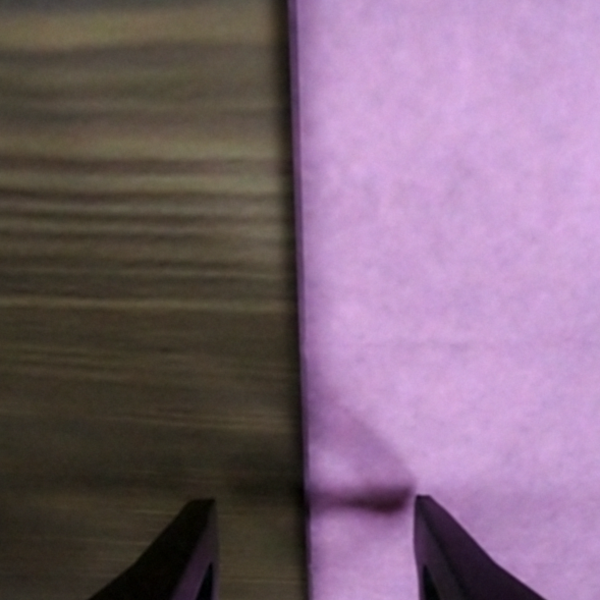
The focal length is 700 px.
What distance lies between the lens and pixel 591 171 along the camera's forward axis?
10.4 cm

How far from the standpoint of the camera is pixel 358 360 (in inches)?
5.11

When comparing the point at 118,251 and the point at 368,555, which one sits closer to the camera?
the point at 118,251

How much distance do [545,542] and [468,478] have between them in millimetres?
34

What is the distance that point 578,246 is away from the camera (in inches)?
4.45

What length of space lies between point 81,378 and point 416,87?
87mm

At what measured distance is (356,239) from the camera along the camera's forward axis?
0.370 ft

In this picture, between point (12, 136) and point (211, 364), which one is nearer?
point (12, 136)

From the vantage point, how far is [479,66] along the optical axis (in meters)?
0.095

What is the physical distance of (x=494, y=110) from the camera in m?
0.099

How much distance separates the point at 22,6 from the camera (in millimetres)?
96

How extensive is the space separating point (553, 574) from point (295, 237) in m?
0.120

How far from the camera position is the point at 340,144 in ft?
0.336

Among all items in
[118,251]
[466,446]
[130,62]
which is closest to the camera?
[130,62]

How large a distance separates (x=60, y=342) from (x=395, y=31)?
8.4cm

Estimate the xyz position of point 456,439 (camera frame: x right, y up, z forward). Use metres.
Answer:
(0.032, -0.029, 0.144)

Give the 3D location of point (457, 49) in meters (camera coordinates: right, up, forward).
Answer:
(0.021, 0.033, 0.093)

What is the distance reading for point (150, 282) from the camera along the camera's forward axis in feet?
0.411

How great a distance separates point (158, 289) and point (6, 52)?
4.5cm

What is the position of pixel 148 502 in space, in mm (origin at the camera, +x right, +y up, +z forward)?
(-36, -48, 167)

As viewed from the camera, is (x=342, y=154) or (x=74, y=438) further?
(x=74, y=438)

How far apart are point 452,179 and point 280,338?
4.6 centimetres

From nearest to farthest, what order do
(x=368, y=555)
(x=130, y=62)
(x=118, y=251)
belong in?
(x=130, y=62) < (x=118, y=251) < (x=368, y=555)
